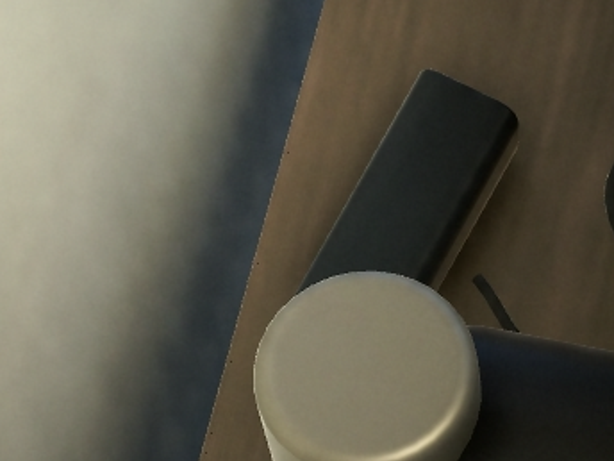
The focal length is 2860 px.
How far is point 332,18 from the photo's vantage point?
104.1 centimetres

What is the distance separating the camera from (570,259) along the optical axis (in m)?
0.985

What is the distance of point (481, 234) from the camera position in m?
0.993

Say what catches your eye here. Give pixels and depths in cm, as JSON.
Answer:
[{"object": "black hub", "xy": [452, 156], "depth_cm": 97.3}]

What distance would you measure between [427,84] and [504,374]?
1.232ft

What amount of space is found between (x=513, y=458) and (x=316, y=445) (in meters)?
0.043

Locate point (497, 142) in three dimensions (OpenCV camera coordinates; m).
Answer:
(0.065, -0.030, 0.976)

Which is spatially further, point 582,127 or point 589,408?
point 582,127

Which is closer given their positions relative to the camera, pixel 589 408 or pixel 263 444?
pixel 589 408

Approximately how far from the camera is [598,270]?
0.982 m

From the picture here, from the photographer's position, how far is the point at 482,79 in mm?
1023

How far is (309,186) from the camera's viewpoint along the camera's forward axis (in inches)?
39.71

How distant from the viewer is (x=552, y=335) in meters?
0.972

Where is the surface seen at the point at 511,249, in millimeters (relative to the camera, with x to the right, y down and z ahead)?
(71, 6, 989)

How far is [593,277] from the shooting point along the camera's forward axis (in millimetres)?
981

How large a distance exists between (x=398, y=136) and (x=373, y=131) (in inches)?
1.52

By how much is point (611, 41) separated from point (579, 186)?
2.39 inches
